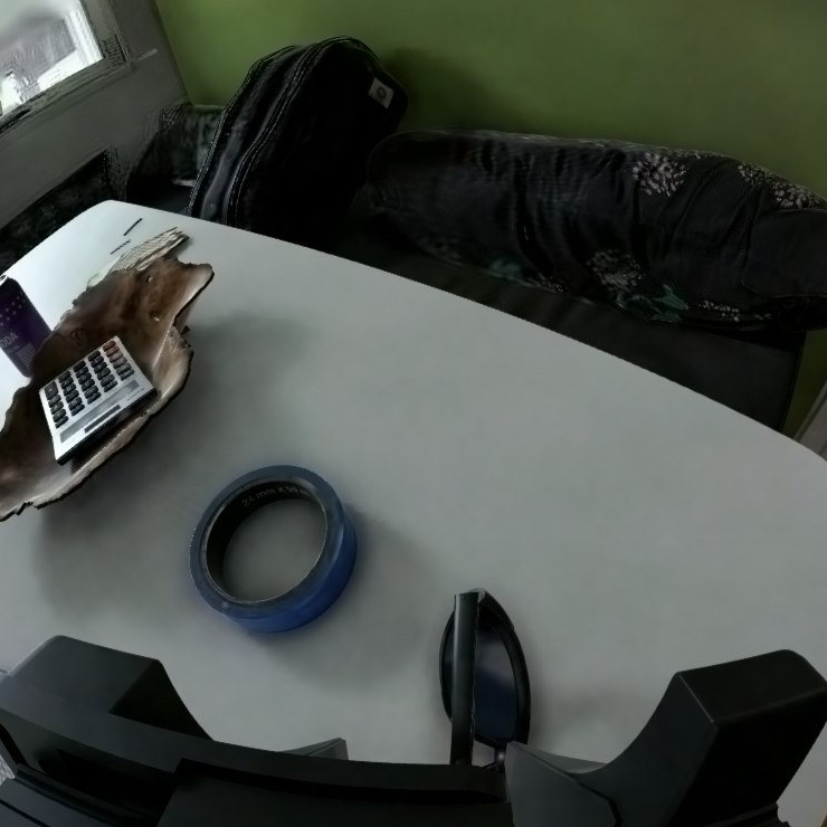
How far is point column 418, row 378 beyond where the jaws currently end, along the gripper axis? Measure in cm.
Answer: 23.1 cm
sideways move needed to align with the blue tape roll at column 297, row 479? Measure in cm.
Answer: left by 7.6 cm
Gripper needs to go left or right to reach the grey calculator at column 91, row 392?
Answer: left
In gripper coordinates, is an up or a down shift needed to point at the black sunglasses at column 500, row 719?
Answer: down
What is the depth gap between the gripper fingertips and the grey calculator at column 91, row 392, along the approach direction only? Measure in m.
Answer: 0.231 m
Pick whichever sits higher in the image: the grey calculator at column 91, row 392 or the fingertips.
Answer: the grey calculator at column 91, row 392
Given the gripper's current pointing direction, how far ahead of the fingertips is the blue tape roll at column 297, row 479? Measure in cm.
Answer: 14.7 cm
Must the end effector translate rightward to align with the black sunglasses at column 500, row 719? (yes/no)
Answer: yes
